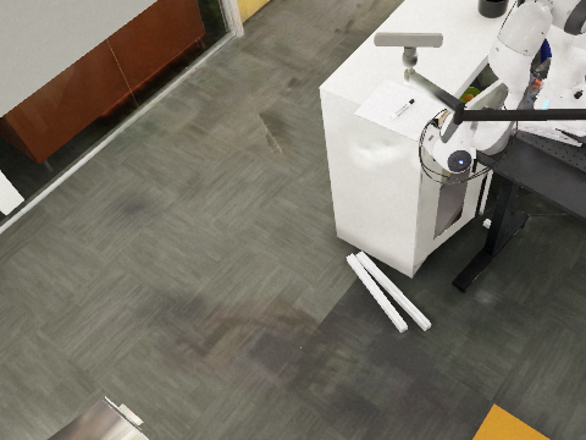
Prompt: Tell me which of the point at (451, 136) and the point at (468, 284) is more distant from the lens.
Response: The point at (468, 284).

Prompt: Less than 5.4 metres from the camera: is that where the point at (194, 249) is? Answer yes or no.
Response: Yes

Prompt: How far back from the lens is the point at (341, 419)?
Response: Somewhere near 2.57 metres.

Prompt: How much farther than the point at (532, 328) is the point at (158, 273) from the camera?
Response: My estimate is 0.44 metres.

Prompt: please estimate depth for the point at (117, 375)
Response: Somewhere near 2.83 metres.

